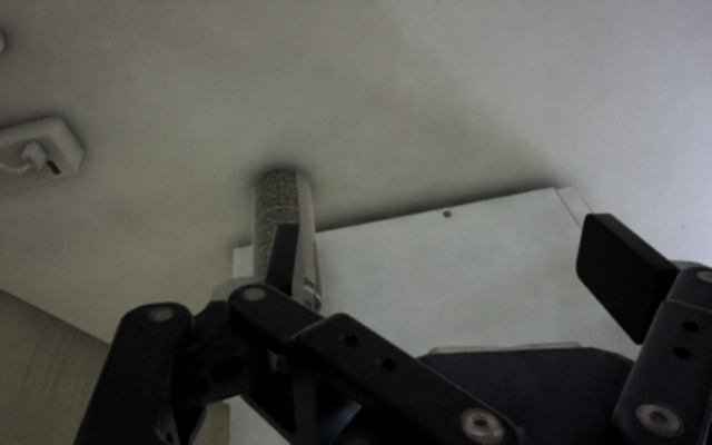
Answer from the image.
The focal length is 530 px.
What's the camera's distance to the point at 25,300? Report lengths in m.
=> Roughly 0.594 metres from the viewpoint.
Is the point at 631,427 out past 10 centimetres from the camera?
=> no
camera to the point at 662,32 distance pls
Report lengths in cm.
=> 48.0 centimetres.
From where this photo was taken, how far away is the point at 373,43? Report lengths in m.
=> Roughly 0.448 metres.
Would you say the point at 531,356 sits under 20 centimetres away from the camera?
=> yes
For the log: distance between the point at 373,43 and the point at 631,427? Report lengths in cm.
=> It comes to 41.5 centimetres.
